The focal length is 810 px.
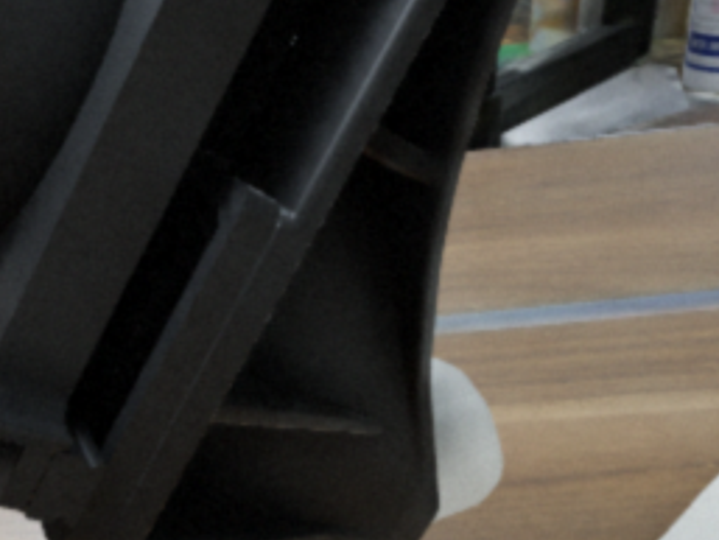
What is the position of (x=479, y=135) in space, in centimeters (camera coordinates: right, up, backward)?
(9.0, 10.6, -69.8)

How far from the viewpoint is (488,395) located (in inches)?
14.04

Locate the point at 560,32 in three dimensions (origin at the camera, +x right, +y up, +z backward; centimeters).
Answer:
(25.0, 30.7, -117.5)

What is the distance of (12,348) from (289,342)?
1.86 inches

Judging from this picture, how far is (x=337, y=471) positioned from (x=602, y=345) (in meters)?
0.28

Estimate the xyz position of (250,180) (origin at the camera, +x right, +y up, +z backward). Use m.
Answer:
(-0.014, 0.011, -0.102)

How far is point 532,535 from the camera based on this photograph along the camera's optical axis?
281 millimetres

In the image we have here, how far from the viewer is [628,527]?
286mm

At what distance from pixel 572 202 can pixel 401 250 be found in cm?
44.8

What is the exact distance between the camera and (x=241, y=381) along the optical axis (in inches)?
4.44

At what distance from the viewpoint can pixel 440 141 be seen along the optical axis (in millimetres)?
108

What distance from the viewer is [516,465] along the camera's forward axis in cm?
31.4

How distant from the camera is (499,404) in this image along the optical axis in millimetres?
351

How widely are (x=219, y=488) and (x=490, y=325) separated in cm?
29.9

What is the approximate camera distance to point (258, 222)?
0.294 ft

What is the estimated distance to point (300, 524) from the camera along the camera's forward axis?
135mm

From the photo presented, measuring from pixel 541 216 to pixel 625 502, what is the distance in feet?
0.86
